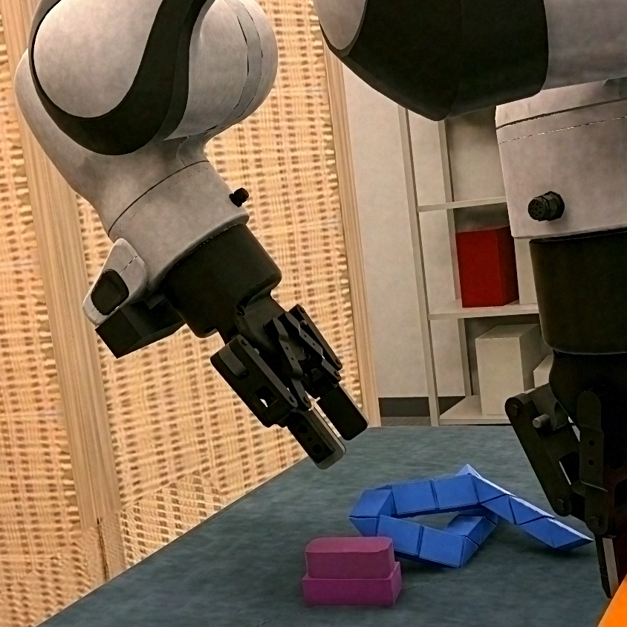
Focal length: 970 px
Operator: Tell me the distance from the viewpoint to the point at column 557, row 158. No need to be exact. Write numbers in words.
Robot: thirty-seven centimetres
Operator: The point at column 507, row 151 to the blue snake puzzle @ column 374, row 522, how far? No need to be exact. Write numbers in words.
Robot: thirty-eight centimetres
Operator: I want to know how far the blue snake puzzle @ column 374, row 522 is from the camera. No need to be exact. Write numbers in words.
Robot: seventy centimetres
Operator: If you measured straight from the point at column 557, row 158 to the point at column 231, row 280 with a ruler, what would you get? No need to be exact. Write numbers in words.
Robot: thirty-two centimetres
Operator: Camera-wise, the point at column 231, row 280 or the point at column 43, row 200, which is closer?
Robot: the point at column 231, row 280
